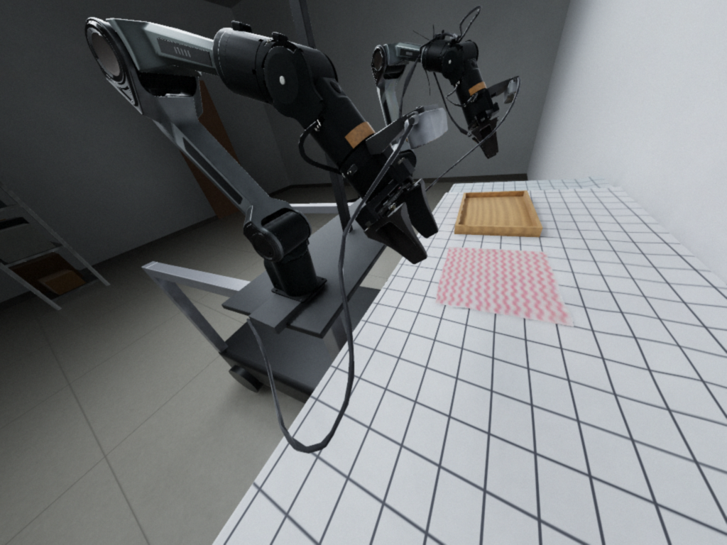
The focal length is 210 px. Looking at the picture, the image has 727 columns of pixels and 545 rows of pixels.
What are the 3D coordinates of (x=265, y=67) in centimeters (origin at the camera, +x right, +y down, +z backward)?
(-9.6, -20.2, -21.0)

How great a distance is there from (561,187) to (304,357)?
3.951 feet

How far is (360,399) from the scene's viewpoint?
277mm

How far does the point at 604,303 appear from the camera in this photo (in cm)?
33.6

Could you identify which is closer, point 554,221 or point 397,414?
point 397,414

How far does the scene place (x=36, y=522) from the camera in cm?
82.0

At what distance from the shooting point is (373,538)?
18.2cm

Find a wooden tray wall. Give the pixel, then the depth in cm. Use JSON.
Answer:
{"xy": [502, 230], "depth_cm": 53.8}

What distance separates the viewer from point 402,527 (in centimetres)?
18.5

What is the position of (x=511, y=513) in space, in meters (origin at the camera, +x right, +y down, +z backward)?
(0.126, 0.205, -0.182)

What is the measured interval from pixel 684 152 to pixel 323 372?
45.12 inches

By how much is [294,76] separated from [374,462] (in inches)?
15.49

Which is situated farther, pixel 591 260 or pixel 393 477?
pixel 591 260

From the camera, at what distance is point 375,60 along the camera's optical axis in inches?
25.04

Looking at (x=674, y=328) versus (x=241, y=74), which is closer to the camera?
(x=241, y=74)

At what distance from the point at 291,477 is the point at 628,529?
288 millimetres

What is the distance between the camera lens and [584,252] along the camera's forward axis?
0.44 meters

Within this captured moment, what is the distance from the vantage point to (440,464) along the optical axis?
21.4 centimetres
